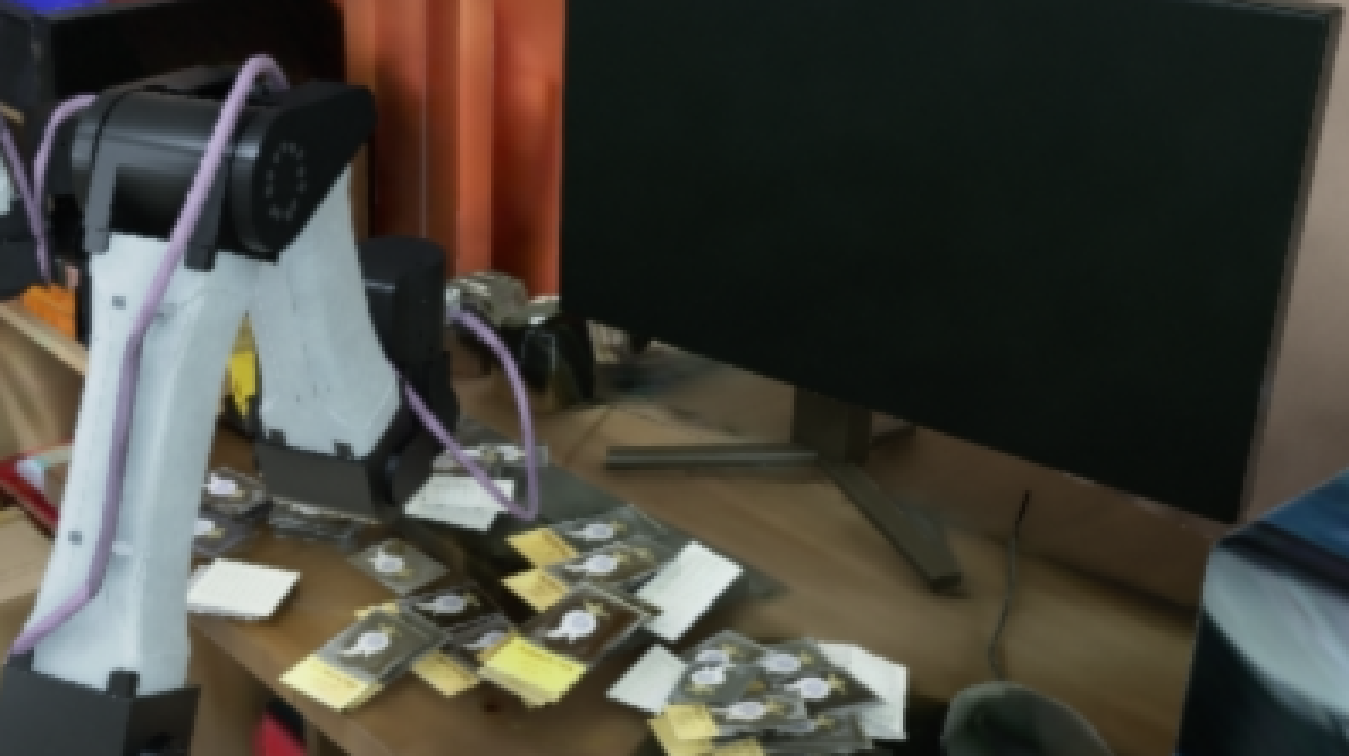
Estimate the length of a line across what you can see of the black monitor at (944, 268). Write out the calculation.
Physical size ≈ 48.9 cm
Edges: (558, 212), (1286, 318)
Size in pixels = sqrt((1286 - 558)^2 + (318 - 212)^2) = 736 px
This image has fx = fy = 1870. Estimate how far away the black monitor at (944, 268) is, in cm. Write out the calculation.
Distance = focal length * physical size / size in pixels = 1870 * 48.9 / 736 = 124.2 cm
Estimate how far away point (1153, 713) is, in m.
1.05
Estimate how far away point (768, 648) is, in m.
1.11
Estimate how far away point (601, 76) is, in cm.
128.2
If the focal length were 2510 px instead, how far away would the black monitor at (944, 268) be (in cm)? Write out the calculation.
Distance = focal length * physical size / size in pixels = 2510 * 48.9 / 736 = 166.8 cm
